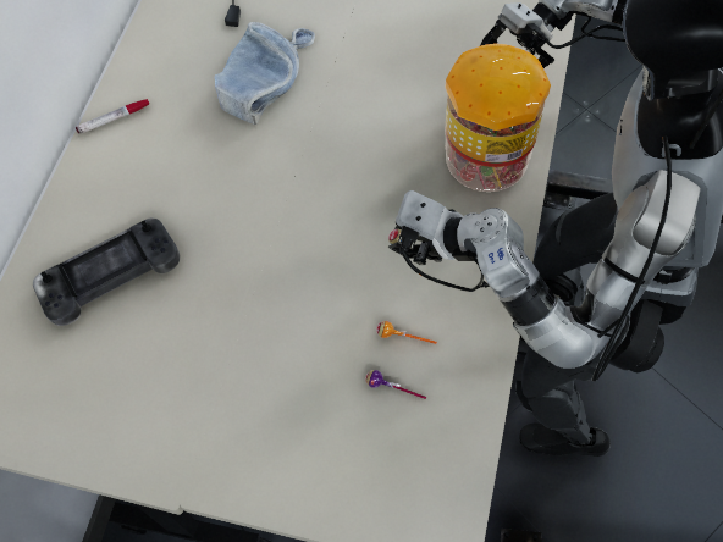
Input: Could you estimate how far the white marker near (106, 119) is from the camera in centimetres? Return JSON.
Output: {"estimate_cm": 144}
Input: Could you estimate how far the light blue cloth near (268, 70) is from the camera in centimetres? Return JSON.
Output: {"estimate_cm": 147}
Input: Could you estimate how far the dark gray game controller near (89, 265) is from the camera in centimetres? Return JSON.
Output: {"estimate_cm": 129}
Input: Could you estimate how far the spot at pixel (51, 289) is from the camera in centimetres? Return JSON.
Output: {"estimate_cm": 126}
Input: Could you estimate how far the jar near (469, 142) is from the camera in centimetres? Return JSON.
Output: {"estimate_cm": 124}
